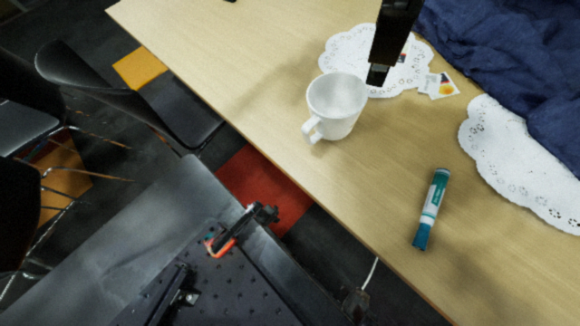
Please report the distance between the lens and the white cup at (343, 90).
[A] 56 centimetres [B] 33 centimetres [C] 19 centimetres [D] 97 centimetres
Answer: B
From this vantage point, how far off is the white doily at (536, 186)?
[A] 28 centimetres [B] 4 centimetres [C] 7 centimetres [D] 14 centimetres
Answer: A
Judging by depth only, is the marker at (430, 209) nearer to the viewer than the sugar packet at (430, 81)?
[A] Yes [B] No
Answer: A
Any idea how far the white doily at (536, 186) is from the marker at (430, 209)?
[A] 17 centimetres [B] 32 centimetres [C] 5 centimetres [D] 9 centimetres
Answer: A
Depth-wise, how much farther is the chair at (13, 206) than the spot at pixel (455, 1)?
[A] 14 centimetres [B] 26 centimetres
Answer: B
